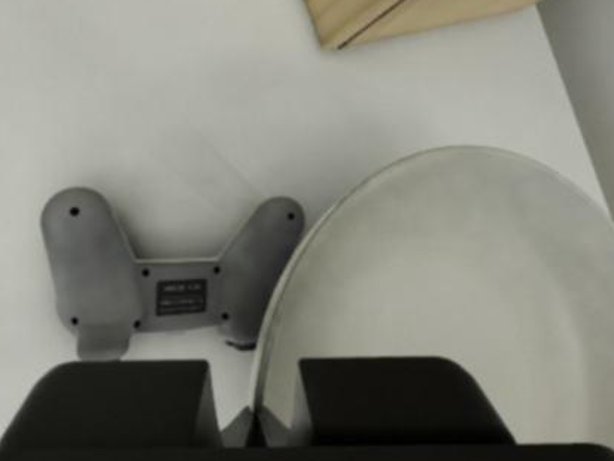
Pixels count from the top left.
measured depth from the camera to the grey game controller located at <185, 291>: 8.7 inches
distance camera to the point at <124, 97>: 8.9 inches
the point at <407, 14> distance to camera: 11.5 inches
